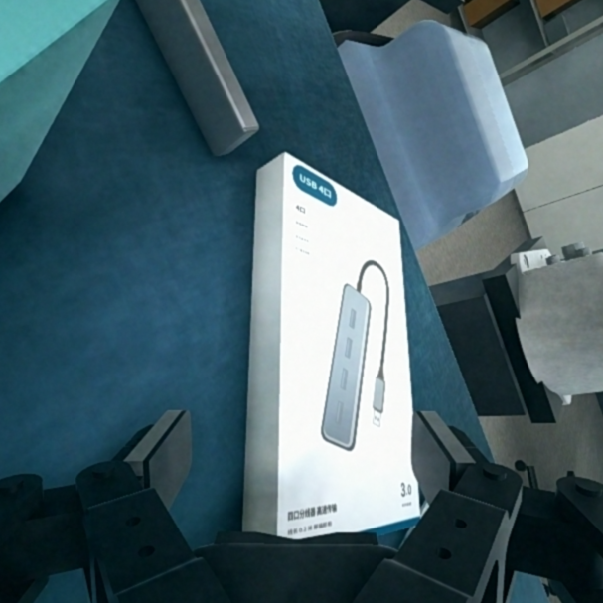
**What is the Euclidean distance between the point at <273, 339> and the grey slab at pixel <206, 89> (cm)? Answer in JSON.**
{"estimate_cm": 12.2}

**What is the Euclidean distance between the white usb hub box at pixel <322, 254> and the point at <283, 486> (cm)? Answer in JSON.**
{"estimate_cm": 11.6}

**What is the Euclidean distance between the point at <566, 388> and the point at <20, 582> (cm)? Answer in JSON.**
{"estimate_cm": 50.0}

